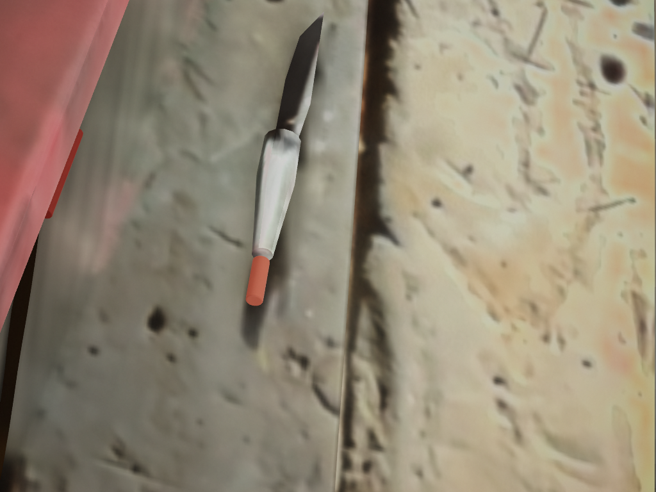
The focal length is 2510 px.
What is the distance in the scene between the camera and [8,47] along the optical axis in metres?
1.085

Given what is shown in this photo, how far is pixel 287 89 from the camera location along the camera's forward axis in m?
1.234

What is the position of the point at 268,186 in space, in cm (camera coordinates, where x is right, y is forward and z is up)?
(-2.8, 117.3, 2.8)

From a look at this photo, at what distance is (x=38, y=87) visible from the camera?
107.9cm

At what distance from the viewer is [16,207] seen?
41.04 inches

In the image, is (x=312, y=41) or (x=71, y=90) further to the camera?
(x=312, y=41)

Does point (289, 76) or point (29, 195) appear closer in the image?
point (29, 195)

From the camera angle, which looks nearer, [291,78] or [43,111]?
[43,111]

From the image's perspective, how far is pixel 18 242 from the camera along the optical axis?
104.1cm

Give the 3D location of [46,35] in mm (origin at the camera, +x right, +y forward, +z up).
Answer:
(-123, 1096, 92)

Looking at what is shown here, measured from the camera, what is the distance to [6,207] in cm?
104.0

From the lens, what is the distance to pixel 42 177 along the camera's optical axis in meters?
1.061

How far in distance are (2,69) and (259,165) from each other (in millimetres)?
158

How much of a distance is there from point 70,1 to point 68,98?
2.06 inches

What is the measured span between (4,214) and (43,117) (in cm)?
5.5

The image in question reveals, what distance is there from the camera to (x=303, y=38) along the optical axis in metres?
1.260

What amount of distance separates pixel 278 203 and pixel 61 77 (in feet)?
0.443
